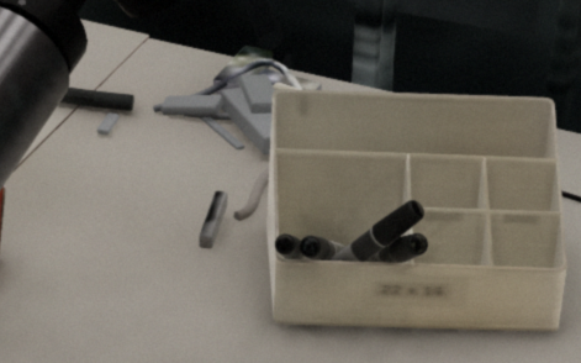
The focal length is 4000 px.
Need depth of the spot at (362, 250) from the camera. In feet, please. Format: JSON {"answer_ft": 10.0}
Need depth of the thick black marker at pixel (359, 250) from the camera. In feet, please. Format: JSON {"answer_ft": 10.0}
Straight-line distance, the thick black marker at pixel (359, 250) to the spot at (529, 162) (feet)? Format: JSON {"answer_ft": 0.6}
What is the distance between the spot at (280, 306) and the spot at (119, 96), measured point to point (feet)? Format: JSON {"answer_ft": 1.2}
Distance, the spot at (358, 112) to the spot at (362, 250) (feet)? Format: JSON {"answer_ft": 0.5}
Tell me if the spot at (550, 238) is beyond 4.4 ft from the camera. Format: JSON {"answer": true}
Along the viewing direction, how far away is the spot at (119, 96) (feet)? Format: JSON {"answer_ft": 11.0}
